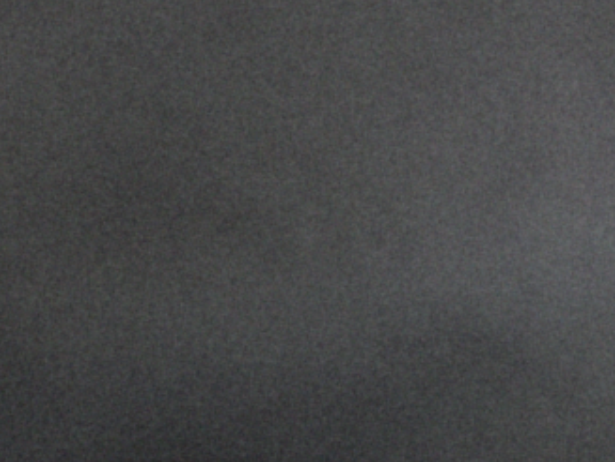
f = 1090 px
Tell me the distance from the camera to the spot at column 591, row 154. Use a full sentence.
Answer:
The camera sees the spot at column 591, row 154 at a depth of 13.7 centimetres.
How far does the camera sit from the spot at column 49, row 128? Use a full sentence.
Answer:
The spot at column 49, row 128 appears at a camera distance of 13.4 centimetres.
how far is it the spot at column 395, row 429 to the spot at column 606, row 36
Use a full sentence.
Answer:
The spot at column 395, row 429 and the spot at column 606, row 36 sit about 5.8 centimetres from each other.
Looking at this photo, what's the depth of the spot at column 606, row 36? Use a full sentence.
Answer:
The spot at column 606, row 36 appears at a camera distance of 14.2 centimetres.
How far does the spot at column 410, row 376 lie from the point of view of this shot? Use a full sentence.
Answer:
The spot at column 410, row 376 has a depth from the camera of 12.6 centimetres.
